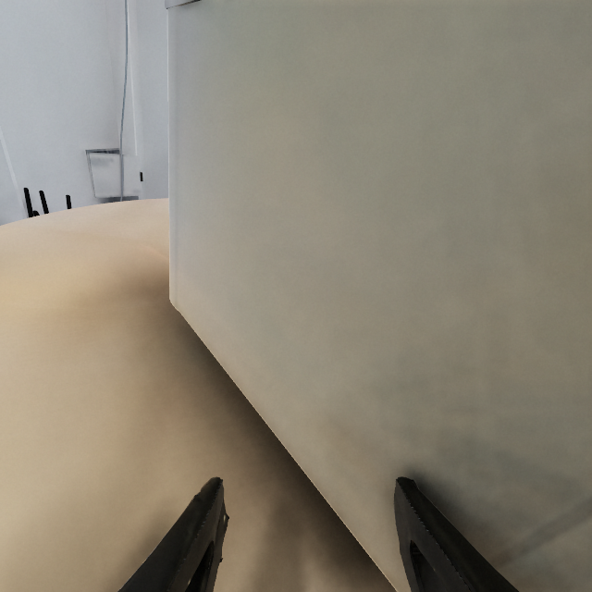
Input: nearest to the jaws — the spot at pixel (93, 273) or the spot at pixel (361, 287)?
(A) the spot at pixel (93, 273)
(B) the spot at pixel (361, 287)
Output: (B)
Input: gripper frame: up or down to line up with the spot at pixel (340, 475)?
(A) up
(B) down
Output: (B)
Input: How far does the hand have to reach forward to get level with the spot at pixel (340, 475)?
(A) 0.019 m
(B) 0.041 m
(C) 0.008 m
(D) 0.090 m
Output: (A)
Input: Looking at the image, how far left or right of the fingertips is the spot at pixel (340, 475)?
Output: Right 0.014 m
